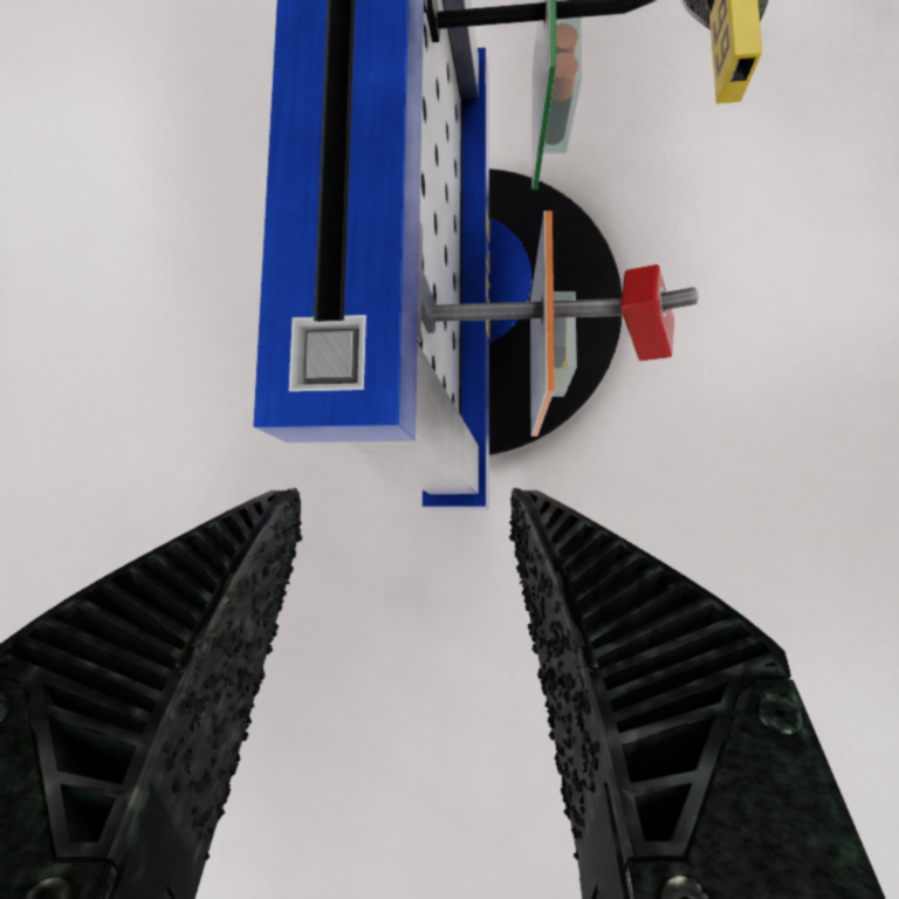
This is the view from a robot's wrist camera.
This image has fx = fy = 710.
gripper to the red block located at (x=647, y=329): go left or go right? Answer in a sentence. Relative to the gripper, the red block located at (x=647, y=329) is on the right.
Forward gap along the gripper's pointing direction between gripper tips and the rail? Answer in a sentence. The approach-axis offset between the TCP and the rail is 0.8 inches.
Sideways distance, fingertips to the yellow block located at (x=729, y=42)? Answer in a sentence. The side-to-side move that centers the gripper on the yellow block located at (x=729, y=42) is 3.2 inches to the right.
